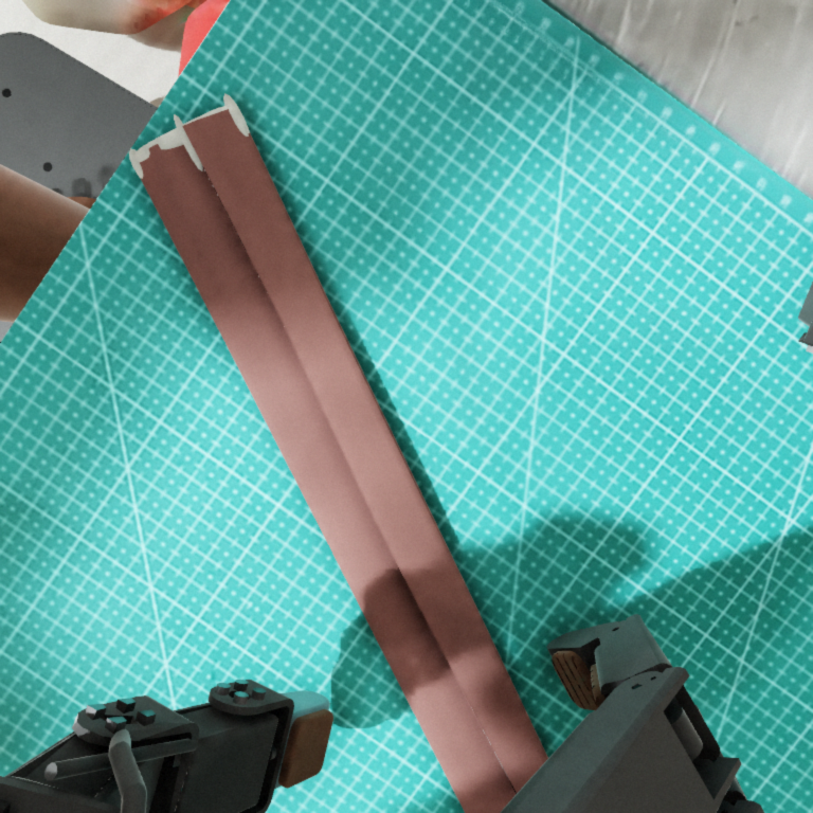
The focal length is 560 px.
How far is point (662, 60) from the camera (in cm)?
18.5
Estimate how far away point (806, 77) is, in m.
0.185
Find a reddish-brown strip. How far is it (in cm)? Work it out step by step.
Position in the image: (244, 231)
Opposite edges: (297, 483), (393, 434)
Apparent size = sqrt((393 - 297)**2 + (483 - 434)**2) = 108 px
Actual size ~ 3.6 cm
Distance = focal length * actual size / apparent size = 560 * 3.6 / 108 = 18.7 cm
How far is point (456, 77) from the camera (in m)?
0.183
